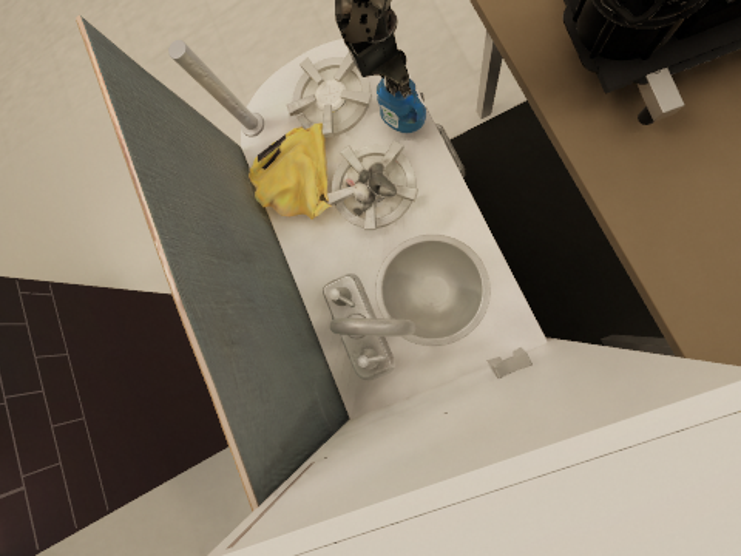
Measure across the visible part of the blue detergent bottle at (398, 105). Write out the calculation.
Actual size ~ 6.1 cm
Edges: (380, 105), (424, 105)
Size in the image = 424 - 380 = 44 px
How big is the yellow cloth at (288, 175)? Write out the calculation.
Actual size ~ 13.7 cm
Edges: (284, 134), (293, 216)
Size in the image = sqrt((293 - 284)**2 + (216 - 134)**2) = 82 px
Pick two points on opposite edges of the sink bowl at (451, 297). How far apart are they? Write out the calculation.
Actual size ~ 16.0 cm
Edges: (393, 249), (473, 329)
Size in the image = sqrt((473 - 393)**2 + (329 - 249)**2) = 113 px
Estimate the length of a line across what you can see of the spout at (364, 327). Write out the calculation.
Actual size ~ 9.7 cm
Edges: (330, 327), (414, 327)
Size in the image = 414 - 330 = 84 px
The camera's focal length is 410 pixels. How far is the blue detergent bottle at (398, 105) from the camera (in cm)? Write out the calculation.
Distance = focal length * actual size / size in the image = 410 * 6.1 / 44 = 56.8 cm
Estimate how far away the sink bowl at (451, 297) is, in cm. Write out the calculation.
Distance = focal length * actual size / size in the image = 410 * 16.0 / 113 = 58.1 cm
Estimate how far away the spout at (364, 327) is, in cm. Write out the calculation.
Distance = focal length * actual size / size in the image = 410 * 9.7 / 84 = 47.3 cm
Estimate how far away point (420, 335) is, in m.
0.59
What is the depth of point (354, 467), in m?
0.32
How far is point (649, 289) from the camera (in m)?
0.43
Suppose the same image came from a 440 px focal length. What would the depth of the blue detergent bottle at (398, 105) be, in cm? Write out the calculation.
Distance = focal length * actual size / size in the image = 440 * 6.1 / 44 = 61.0 cm
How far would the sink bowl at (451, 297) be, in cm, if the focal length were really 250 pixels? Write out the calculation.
Distance = focal length * actual size / size in the image = 250 * 16.0 / 113 = 35.4 cm
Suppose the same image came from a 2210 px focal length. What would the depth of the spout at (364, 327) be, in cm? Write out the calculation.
Distance = focal length * actual size / size in the image = 2210 * 9.7 / 84 = 255.2 cm
